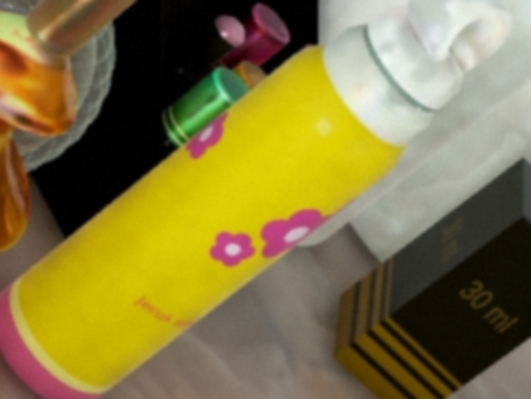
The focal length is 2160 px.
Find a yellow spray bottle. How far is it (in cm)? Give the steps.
Position in the image: (342, 144)
Opposite edges: (162, 162), (253, 276)
Size in pixels = sqrt((253 - 162)^2 + (276 - 162)^2) = 146 px
Physical size ≈ 4.6 cm
Distance from the camera = focal length * physical size / size in pixels = 2160 * 4.6 / 146 = 68.1 cm
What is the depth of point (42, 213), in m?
0.768
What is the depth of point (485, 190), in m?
0.893
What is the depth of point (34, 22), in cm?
62.3
